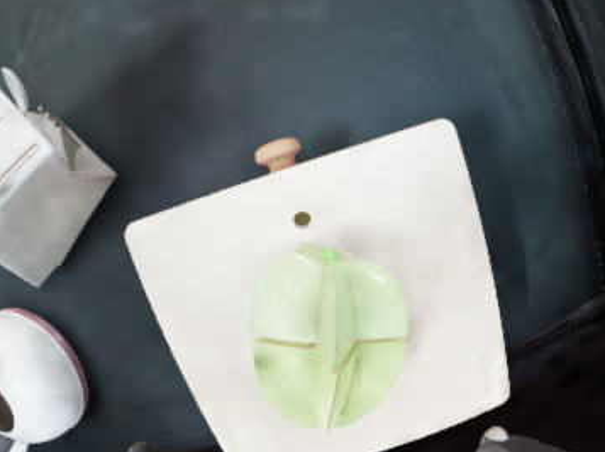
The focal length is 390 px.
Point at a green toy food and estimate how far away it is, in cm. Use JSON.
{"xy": [334, 290], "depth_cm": 11.1}
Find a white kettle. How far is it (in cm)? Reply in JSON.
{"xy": [5, 380], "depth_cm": 21.5}
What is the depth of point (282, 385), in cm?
13.0
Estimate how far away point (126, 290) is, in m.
0.272
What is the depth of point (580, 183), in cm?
26.2
